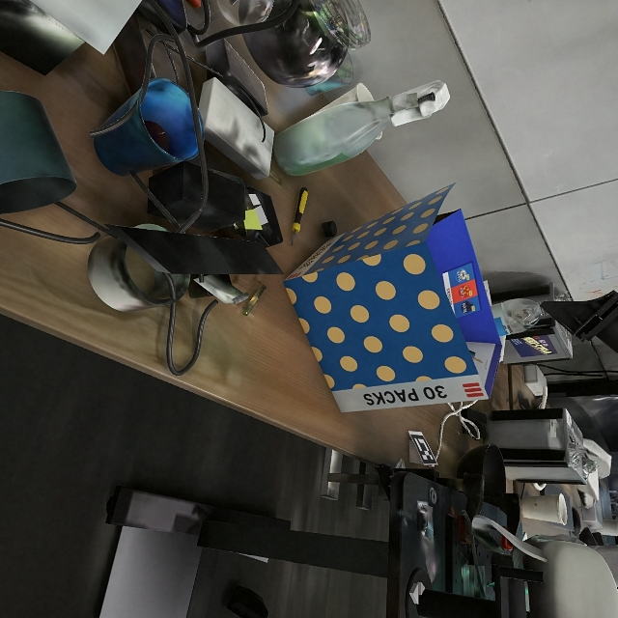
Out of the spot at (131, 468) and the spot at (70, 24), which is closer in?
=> The spot at (70, 24).
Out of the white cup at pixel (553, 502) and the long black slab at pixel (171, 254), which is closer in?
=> The long black slab.
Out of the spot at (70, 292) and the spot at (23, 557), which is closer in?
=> The spot at (70, 292).
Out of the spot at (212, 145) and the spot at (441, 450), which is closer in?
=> The spot at (212, 145).
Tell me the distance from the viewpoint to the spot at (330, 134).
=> Around 69.4 cm.
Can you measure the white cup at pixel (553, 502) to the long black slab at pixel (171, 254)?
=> Around 143.2 cm.
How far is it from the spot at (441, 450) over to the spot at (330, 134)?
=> Around 73.5 cm.
